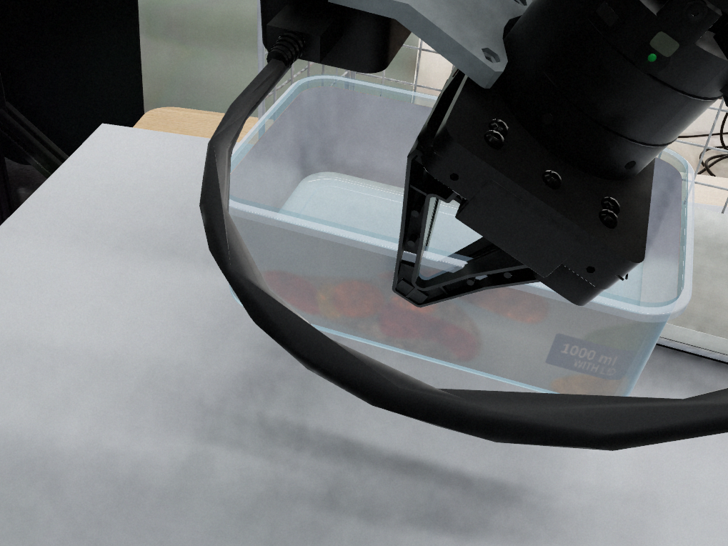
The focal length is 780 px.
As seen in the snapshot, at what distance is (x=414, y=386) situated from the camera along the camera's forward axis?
0.335 feet

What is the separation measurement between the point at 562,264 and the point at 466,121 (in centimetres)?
4.6

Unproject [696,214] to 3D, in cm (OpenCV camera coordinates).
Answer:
(22.4, -3.9, 52.9)

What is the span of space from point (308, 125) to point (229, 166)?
23.8 centimetres

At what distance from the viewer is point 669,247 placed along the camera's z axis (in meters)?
0.334

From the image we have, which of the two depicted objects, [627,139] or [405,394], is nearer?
[405,394]

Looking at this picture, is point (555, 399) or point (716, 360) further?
point (716, 360)

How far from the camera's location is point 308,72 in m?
0.495

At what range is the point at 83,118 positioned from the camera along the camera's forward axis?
149.2 cm

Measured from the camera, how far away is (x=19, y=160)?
1.588 m

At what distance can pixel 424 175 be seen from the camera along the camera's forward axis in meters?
0.253

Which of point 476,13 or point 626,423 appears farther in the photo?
point 476,13

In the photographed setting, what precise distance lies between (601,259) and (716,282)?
29.1 cm

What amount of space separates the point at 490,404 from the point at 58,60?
151.6 cm

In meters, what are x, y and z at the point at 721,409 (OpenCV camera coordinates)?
(0.040, 0.015, 0.087)

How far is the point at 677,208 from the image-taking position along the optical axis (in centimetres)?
34.1

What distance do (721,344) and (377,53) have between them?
0.280m

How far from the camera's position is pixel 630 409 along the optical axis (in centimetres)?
9.0

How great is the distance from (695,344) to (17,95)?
1418 mm

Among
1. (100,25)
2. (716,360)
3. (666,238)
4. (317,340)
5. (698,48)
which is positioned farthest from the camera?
(100,25)

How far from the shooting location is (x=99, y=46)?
1.400m

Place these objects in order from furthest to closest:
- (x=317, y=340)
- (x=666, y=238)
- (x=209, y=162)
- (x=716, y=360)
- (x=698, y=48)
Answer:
(x=716, y=360)
(x=666, y=238)
(x=698, y=48)
(x=209, y=162)
(x=317, y=340)

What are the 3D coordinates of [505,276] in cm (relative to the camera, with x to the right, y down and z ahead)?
(4.9, 0.1, 27.2)
